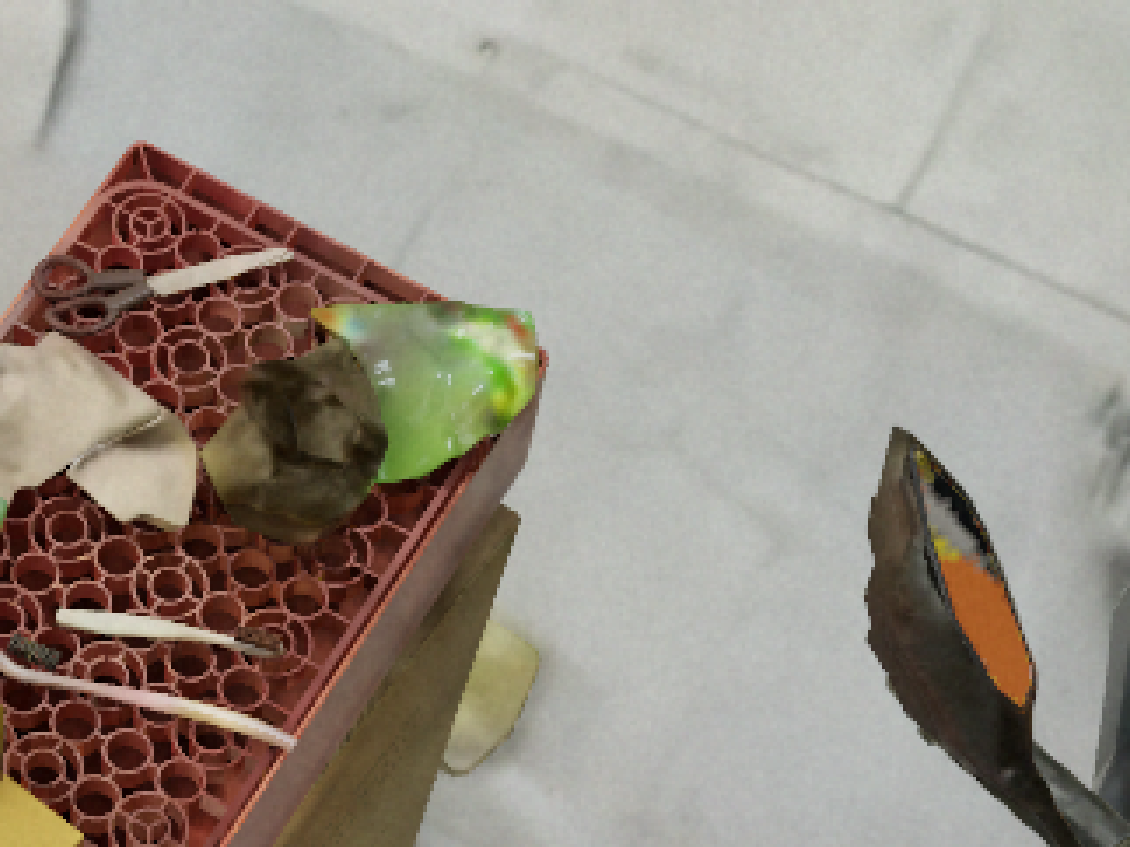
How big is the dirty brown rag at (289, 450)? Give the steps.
True span ~ 11.4 cm
Edges: (217, 487), (379, 406)
Apparent span = sqrt((379 - 217)**2 + (487 - 406)**2) = 181 px
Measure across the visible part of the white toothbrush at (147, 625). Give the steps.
True span ~ 13.5 cm
Edges: (58, 612), (283, 645)
Apparent span = sqrt((283 - 58)**2 + (645 - 612)**2) = 227 px
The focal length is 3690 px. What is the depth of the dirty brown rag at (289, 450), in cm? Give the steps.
Depth = focal length * true span / apparent span = 3690 * 11.4 / 181 = 232.4 cm
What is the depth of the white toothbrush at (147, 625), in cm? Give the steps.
Depth = focal length * true span / apparent span = 3690 * 13.5 / 227 = 219.4 cm
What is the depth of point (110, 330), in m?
2.289
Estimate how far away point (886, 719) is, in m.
2.889
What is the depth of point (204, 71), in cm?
313.9
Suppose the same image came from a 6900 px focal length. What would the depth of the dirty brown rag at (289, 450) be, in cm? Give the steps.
Depth = focal length * true span / apparent span = 6900 * 11.4 / 181 = 434.6 cm
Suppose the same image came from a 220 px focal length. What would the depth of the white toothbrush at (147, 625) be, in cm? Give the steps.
Depth = focal length * true span / apparent span = 220 * 13.5 / 227 = 13.1 cm
